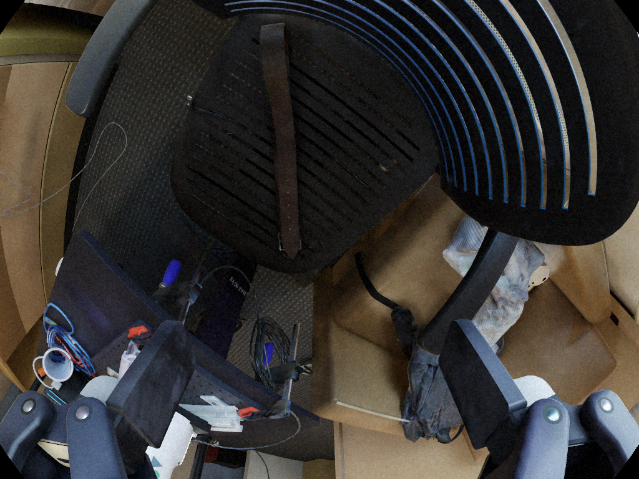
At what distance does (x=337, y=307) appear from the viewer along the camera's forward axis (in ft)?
2.54

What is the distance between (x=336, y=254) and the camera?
1.843ft

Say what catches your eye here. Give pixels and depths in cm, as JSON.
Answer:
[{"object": "belt", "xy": [281, 133], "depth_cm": 46.6}, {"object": "black chair", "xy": [352, 47], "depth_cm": 39.5}, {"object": "dark grey backpack", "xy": [425, 391], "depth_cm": 57.6}]

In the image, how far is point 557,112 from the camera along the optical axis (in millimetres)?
122

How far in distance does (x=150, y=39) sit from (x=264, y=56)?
2.540ft

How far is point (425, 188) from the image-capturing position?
0.69 metres

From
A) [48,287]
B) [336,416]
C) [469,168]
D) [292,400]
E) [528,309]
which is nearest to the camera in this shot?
[469,168]

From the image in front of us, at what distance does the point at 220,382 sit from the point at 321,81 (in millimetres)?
582

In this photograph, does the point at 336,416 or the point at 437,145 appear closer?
the point at 437,145

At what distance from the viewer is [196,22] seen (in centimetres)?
61.5

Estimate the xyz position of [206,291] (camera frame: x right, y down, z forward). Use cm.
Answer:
(-43.5, 20.1, 93.4)

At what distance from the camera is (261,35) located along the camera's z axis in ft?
1.01

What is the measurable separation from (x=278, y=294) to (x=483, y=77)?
3.697 ft

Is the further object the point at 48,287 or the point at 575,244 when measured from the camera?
the point at 48,287

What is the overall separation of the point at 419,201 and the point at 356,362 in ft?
1.59

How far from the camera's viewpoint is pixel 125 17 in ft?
0.47

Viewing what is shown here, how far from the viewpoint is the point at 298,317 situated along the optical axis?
4.071 ft

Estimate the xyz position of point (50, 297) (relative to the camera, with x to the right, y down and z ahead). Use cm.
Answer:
(-54.6, 11.7, 32.0)
